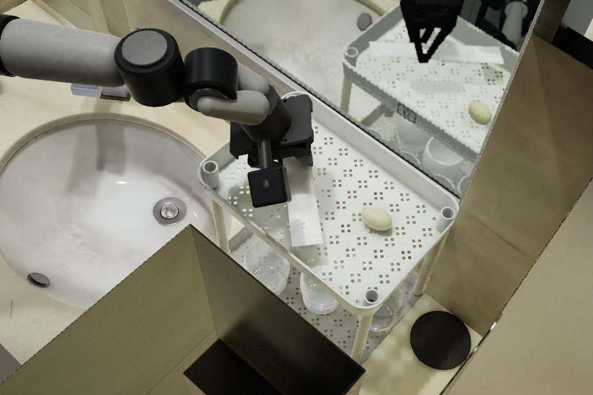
Measured across, the black coaster comes to 9.1 cm.
The z-distance from the camera to the cream soap bar is 86.9 cm.
